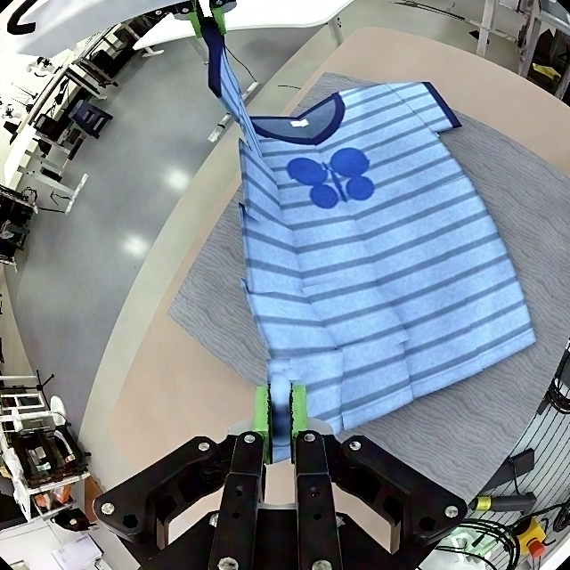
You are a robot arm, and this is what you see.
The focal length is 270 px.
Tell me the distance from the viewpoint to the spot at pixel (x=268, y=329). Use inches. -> 7.1 inches
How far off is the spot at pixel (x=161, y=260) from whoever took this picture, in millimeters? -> 1646 millimeters
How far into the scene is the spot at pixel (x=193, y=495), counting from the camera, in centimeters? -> 8.7 centimeters
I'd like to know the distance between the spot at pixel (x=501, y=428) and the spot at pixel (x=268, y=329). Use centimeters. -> 27.9 centimeters
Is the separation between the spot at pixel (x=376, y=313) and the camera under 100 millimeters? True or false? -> False
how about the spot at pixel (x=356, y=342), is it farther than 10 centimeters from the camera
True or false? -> True
